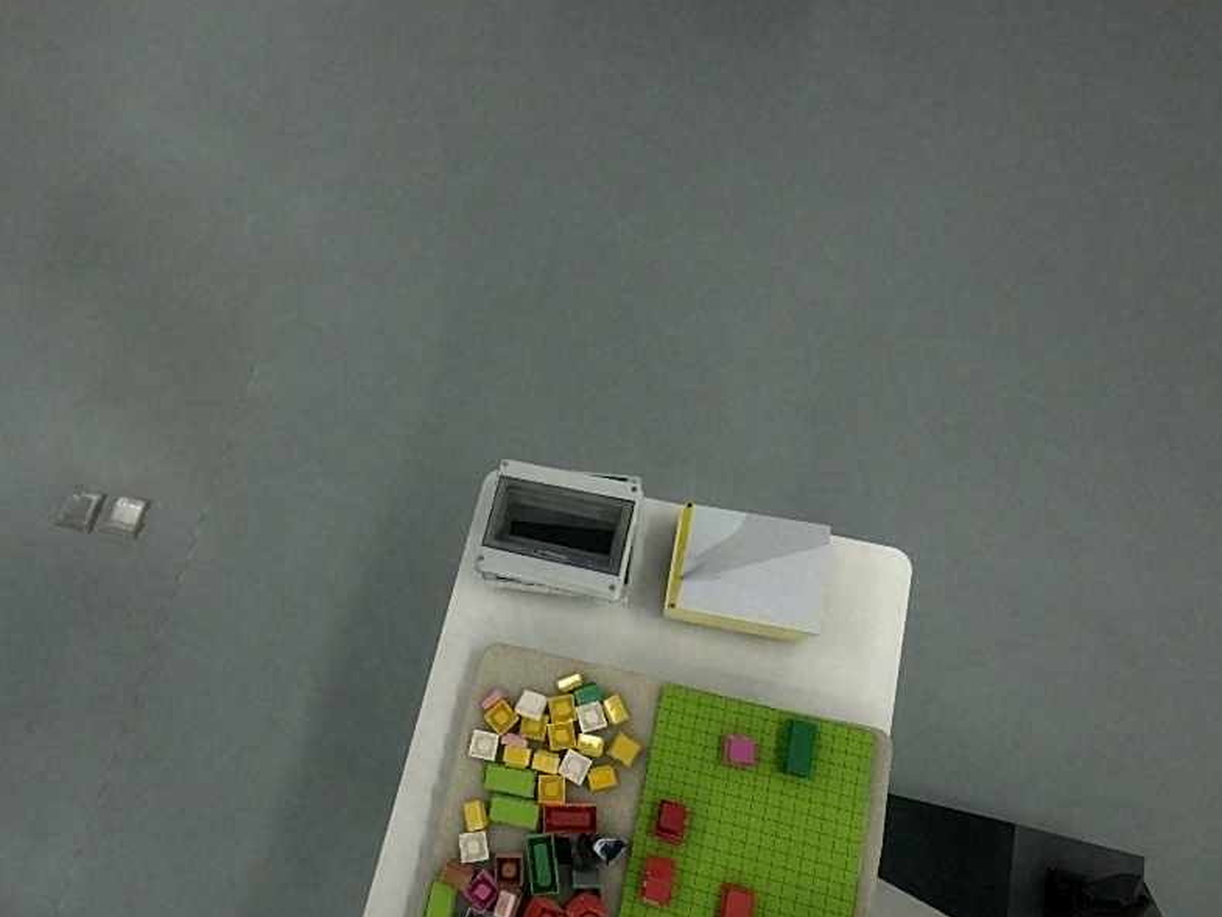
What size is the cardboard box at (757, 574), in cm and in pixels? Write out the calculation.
Real size ≈ 18.6 cm
Opposite edges: (672, 561), (824, 585)
Size in the image = sqrt((824 - 672)^2 + (585 - 561)^2) = 154 px
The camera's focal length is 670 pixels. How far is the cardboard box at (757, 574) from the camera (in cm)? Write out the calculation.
Distance from the camera = focal length * real size / size in the image = 670 * 18.6 / 154 = 80.9 cm
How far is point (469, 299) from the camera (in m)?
1.942
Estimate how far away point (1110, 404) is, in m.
1.664
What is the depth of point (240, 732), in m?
1.716
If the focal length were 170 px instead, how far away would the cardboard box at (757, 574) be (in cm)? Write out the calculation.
Distance from the camera = focal length * real size / size in the image = 170 * 18.6 / 154 = 20.5 cm
